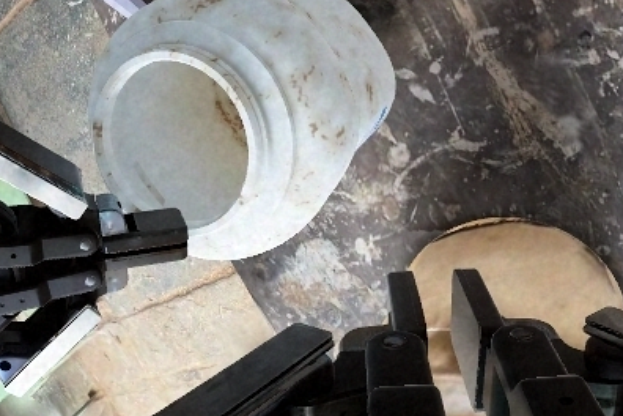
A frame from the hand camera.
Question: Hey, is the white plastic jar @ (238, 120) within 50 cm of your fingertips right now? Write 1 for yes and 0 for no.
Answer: 1

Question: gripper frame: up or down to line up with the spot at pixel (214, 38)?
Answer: up

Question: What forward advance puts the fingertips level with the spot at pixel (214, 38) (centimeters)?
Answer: 10.4 cm

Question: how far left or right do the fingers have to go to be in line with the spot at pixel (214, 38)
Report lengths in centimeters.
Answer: 7.8 cm to the left

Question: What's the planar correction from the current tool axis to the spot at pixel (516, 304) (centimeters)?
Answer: 6.9 cm to the right, 7.4 cm down

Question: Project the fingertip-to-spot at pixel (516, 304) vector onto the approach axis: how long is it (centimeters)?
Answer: 15.0 cm

